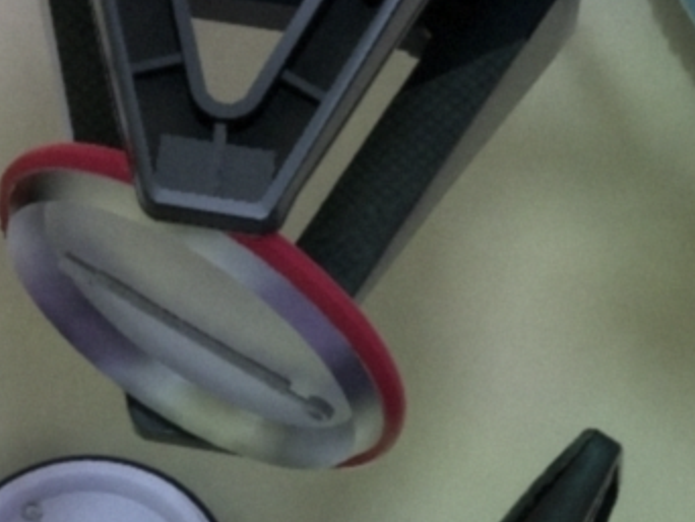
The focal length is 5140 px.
Work out how far the round brooch @ column 275, row 397 is from the camera's viewpoint.
=> I'd estimate 55.4 cm.
Camera distance of the spot at column 13, row 317?
=> 78.0 cm.
Estimate how far from the lens the spot at column 41, row 155 is.
=> 53.4 cm or so.
Which of the spot at column 47, row 232 and the spot at column 592, row 346 is at the greater distance from the camera?
=> It's the spot at column 592, row 346.
whats closer to the camera the spot at column 653, row 116 or the spot at column 397, row 126
=> The spot at column 397, row 126, I think.
